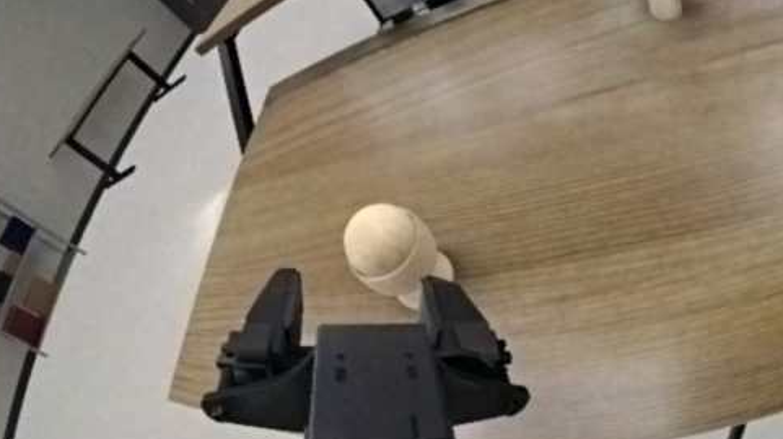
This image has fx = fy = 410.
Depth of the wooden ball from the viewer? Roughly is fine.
21 centimetres
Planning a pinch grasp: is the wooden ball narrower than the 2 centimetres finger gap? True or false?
false
